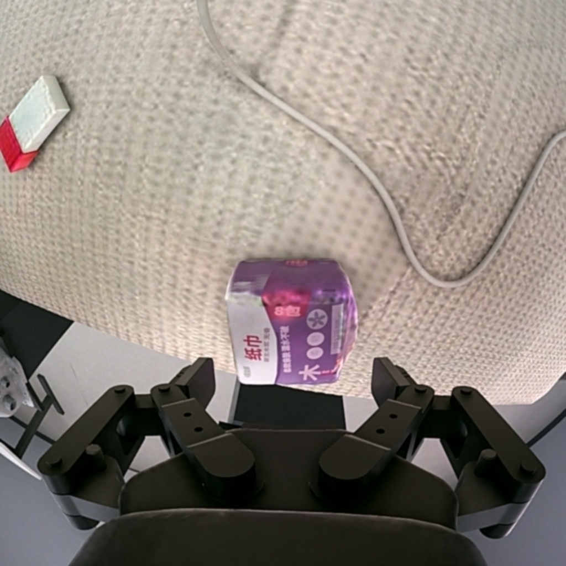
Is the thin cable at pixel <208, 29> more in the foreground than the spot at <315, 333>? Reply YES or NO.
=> YES.
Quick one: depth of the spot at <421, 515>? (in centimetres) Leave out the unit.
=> 4.0
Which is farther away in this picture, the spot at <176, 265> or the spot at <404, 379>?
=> spot at <176, 265>
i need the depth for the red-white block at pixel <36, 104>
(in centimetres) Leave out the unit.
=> 10.6
